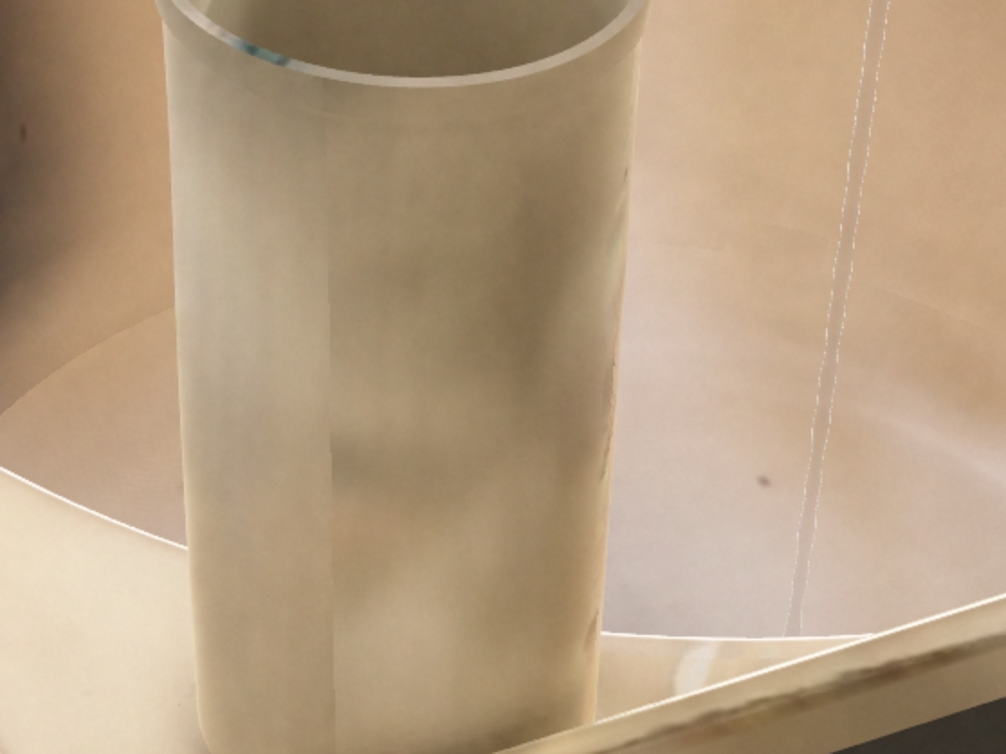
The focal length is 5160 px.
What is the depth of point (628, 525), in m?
1.431
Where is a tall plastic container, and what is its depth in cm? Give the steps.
Pixel: (343, 630)
Edges: (176, 329), (623, 301)
Apparent span = √((623 - 176)² + (329 - 301)²) = 448 px
Physical span ≈ 8.1 cm
Distance = focal length · physical span / apparent span = 5160 · 8.1 / 448 = 93.3 cm
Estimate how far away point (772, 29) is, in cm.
146.8
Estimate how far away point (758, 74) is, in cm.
147.4
